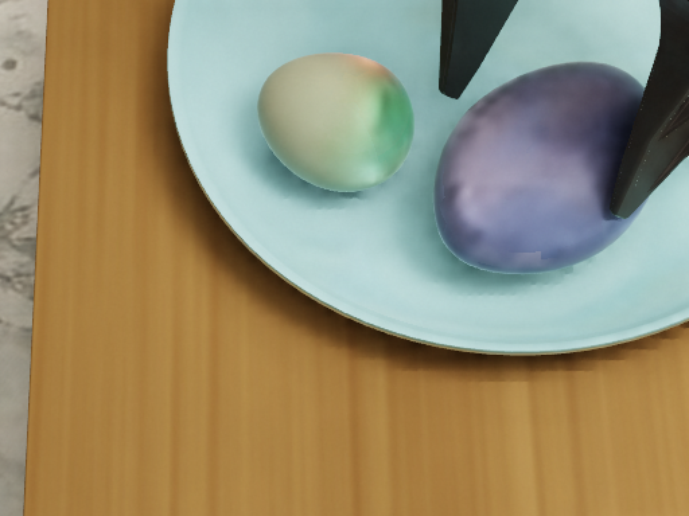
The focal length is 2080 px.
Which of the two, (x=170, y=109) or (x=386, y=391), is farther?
(x=170, y=109)

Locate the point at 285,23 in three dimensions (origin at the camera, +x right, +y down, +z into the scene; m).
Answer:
(-0.022, -0.087, 0.768)

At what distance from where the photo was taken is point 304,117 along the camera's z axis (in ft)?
2.301

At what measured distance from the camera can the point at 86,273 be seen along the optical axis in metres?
0.726

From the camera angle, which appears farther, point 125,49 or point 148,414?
point 125,49

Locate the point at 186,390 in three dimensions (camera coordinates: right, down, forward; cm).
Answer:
(-5.3, 4.5, 70.2)

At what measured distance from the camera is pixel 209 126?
73.8cm

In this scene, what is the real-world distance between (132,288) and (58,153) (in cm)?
6.4

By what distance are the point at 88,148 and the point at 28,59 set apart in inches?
7.03

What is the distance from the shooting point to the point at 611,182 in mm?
679

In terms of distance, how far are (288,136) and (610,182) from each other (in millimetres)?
110

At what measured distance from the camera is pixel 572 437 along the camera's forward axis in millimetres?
686

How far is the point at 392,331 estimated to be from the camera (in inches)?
26.91

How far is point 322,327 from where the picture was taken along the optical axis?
2.332 feet

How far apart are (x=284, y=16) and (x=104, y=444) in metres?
0.179

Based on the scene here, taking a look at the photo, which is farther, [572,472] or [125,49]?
[125,49]

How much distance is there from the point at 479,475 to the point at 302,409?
0.064 meters

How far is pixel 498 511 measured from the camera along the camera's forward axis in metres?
0.675

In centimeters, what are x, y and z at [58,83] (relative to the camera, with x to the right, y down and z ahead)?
(-10.5, -6.4, 76.6)

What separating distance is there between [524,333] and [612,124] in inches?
2.97

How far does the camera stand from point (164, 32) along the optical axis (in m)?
0.775
